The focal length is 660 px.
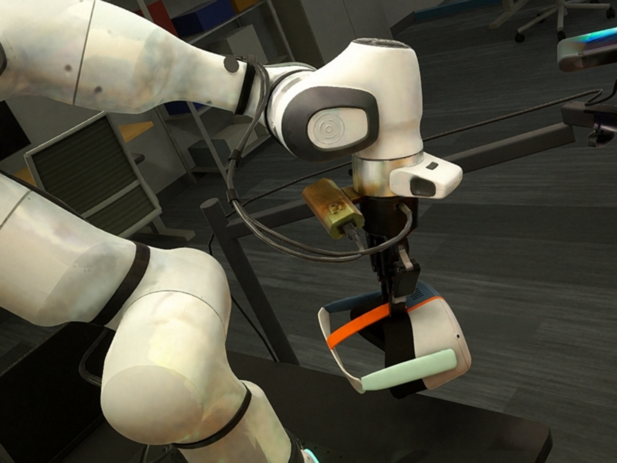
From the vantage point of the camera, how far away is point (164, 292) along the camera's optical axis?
0.662 meters

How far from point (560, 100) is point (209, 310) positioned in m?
0.609

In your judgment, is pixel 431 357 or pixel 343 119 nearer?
pixel 343 119

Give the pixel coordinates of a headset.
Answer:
(432, 343)

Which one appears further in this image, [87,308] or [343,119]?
[343,119]

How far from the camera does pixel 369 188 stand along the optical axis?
79.5cm

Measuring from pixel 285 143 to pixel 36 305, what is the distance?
310 millimetres

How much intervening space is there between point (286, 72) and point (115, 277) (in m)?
0.325

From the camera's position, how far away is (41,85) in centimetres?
64.3

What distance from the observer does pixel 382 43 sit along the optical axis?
73.4 cm

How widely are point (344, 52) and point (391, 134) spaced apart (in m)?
0.107

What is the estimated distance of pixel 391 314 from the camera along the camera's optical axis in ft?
2.897

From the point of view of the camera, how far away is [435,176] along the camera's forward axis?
76.8 cm

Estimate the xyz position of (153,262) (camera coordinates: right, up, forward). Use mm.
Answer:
(-160, -32, 678)

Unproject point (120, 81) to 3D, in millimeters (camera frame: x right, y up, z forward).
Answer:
(-185, 148, 651)

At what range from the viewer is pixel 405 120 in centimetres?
75.6

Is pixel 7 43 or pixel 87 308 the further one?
pixel 87 308

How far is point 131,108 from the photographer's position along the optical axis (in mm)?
682
